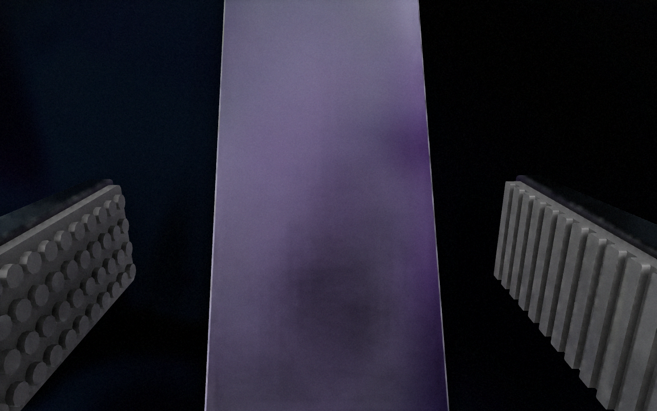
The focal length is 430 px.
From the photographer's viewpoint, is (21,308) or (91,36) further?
(91,36)

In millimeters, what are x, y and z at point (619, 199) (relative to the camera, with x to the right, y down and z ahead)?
(91, -2, 134)

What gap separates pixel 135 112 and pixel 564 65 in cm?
14.3

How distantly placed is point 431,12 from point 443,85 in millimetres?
28

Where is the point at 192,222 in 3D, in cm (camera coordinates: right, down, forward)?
(-4.1, 0.5, 13.0)

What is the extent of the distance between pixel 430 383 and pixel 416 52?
0.095 m

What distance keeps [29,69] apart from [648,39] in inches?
8.21

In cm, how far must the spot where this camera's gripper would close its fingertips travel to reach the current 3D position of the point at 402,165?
3.3

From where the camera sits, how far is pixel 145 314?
123 millimetres

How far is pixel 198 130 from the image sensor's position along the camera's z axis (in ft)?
0.448

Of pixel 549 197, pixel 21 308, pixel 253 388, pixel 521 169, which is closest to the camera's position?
pixel 21 308

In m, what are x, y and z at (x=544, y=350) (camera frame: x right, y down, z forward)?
(0.062, 0.042, 0.123)

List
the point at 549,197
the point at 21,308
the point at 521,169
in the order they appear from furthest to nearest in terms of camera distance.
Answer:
the point at 521,169 > the point at 549,197 > the point at 21,308

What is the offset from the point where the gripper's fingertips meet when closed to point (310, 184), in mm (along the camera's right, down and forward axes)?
(-2, -8, 17)

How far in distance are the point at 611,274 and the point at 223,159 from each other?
9.7 centimetres

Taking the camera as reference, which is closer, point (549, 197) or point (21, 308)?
point (21, 308)

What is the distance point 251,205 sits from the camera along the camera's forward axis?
4.67 inches

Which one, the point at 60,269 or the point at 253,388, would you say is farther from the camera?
the point at 253,388

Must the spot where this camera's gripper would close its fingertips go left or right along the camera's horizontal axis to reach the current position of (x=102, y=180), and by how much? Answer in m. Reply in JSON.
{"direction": "left", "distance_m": 0.043}

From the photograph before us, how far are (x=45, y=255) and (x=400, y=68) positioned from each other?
10.4 cm

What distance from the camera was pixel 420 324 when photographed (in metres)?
0.112

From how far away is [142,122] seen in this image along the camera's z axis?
5.39 inches

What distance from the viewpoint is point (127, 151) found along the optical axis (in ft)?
0.441

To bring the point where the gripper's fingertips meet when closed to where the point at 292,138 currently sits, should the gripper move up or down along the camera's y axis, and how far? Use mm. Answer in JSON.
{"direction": "up", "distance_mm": 21}

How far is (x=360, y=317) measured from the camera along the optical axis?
0.368 ft

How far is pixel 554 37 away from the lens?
147 millimetres

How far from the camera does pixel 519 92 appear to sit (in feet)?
0.465
